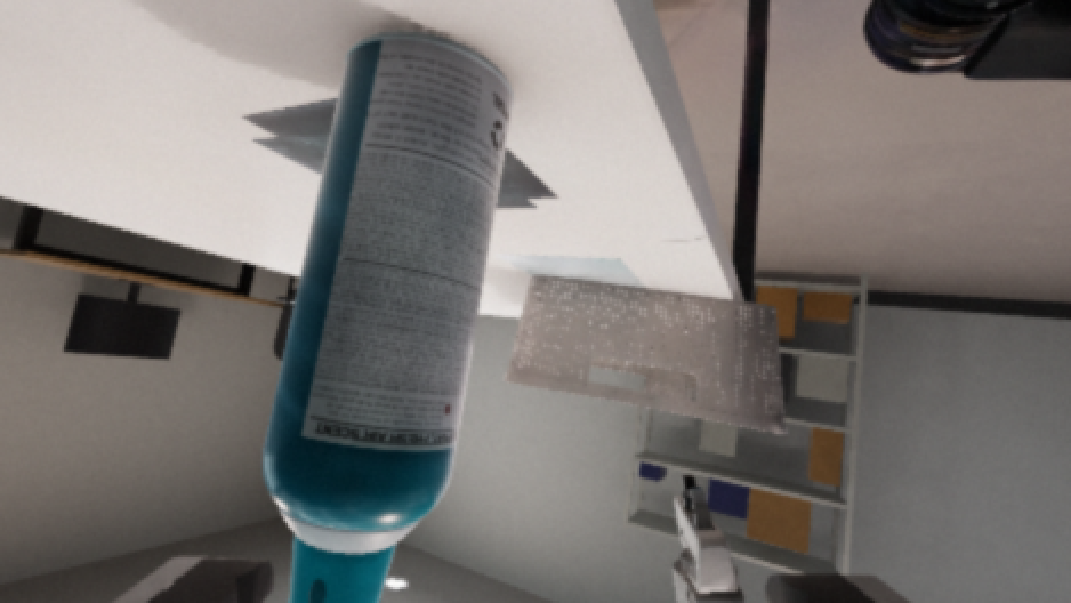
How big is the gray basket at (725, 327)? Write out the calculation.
Physical size ≈ 28.7 cm
Edge pixels: (520, 321), (780, 370)
Size in the image = √((780 − 520)² + (370 − 321)²) = 265 px
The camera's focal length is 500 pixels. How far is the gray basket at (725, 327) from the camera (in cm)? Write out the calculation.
Depth = focal length × physical size ÷ size in the image = 500 × 28.7 ÷ 265 = 54.2 cm
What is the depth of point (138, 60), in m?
0.218
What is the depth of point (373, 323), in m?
0.153
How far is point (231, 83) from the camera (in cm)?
22.5
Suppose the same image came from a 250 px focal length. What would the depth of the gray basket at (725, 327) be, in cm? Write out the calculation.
Depth = focal length × physical size ÷ size in the image = 250 × 28.7 ÷ 265 = 27.1 cm
